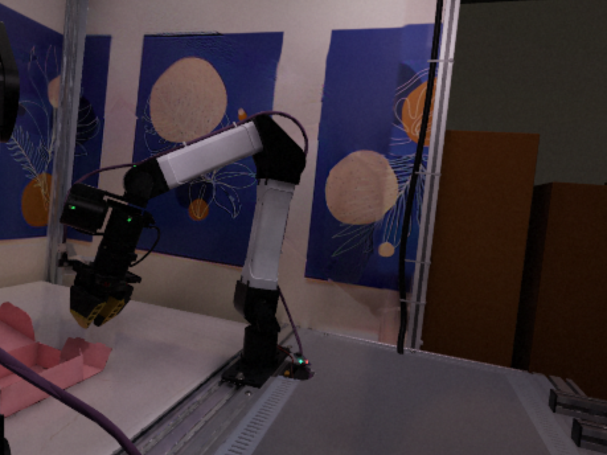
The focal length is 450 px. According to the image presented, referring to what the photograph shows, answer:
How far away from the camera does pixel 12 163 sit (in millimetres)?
1123

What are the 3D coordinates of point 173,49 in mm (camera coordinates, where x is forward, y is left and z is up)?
(1202, 363, 497)

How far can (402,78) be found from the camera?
3.520 ft

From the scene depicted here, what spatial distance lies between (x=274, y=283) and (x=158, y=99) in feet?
2.346

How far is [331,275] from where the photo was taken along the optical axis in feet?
3.692

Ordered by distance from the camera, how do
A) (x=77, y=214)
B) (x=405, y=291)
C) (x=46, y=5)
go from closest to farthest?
(x=77, y=214) → (x=405, y=291) → (x=46, y=5)

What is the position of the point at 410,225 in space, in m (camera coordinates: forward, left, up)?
(1.080, -0.241, 0.006)

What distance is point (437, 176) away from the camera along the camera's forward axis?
1.061 metres

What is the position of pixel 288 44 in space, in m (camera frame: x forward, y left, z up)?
(1.129, 0.041, 0.465)

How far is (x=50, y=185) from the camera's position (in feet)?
4.155

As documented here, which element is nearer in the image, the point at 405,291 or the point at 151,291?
the point at 405,291

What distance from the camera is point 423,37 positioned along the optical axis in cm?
106.0

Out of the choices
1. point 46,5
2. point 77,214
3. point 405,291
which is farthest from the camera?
point 46,5

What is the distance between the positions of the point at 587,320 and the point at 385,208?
55.0 cm

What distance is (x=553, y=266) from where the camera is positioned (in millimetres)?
1179

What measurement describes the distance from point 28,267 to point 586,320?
4.815ft

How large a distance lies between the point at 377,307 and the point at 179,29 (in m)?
0.905

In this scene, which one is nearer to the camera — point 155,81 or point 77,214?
point 77,214

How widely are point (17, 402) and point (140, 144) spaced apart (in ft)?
2.738

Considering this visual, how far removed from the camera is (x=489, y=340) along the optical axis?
1.135 metres

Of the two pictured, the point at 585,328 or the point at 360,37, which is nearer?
the point at 360,37

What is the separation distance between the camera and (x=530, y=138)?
1100mm

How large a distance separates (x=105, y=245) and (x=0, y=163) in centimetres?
65.6
